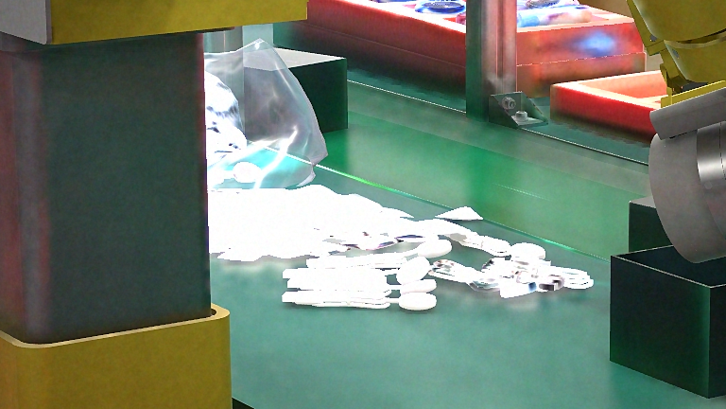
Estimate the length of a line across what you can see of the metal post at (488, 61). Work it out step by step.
Real span: about 5.4 cm
Endpoints: (466, 61), (516, 61)
Span in pixels = 516 - 466 = 50 px
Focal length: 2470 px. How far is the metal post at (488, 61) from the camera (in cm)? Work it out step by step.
Distance from the camera = focal length * real span / span in pixels = 2470 * 5.4 / 50 = 266.8 cm
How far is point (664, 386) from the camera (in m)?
1.629
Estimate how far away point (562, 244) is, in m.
2.083
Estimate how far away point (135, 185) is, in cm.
147.5
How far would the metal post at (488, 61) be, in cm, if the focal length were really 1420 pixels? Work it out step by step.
Distance from the camera = focal length * real span / span in pixels = 1420 * 5.4 / 50 = 153.4 cm
